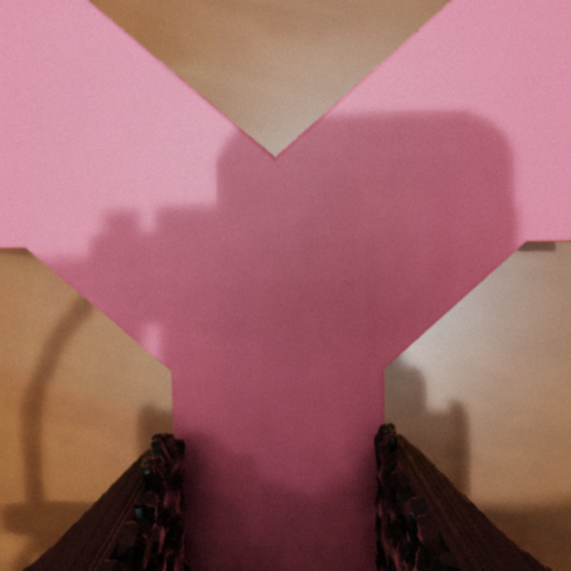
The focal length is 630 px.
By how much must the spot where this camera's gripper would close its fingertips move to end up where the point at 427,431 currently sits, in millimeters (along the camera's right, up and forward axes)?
(46, -18, 100)

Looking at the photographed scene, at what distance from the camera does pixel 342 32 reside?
19.9 centimetres

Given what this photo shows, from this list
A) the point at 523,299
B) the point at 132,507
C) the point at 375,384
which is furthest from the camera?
the point at 523,299

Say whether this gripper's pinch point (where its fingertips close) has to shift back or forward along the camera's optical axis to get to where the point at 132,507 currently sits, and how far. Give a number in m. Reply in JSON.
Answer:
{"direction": "back", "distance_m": 0.028}

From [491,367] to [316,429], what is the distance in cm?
12.1

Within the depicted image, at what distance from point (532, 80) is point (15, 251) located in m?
0.17

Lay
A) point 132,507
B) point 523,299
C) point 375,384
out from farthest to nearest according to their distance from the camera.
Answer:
point 523,299
point 375,384
point 132,507

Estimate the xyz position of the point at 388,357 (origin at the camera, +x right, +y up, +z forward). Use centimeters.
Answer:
(1.5, -1.1, 9.4)

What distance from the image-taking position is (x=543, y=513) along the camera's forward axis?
0.20 meters

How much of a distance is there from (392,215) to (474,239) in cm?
1.3

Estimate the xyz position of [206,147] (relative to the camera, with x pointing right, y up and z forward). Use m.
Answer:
(-0.011, 0.020, 0.090)

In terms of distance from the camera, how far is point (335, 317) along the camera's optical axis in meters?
0.09

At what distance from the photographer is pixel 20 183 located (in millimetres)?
90

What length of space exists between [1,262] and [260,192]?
0.492ft

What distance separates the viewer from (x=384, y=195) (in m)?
0.09

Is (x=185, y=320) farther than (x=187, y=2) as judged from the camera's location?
No

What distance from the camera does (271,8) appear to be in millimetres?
201

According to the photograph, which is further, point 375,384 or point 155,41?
point 155,41

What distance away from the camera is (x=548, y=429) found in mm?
198

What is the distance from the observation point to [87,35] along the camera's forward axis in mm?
88

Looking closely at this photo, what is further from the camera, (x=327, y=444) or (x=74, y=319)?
(x=74, y=319)

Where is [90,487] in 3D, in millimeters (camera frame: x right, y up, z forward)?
(-65, -68, 210)

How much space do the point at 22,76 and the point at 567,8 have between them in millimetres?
77

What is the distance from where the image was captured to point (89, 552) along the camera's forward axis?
0.06 meters

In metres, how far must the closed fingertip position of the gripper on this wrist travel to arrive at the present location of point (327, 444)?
0.01

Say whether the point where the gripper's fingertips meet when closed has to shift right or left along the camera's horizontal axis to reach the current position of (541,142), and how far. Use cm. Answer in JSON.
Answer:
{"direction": "right", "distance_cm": 3.8}

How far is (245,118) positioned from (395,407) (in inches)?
4.13
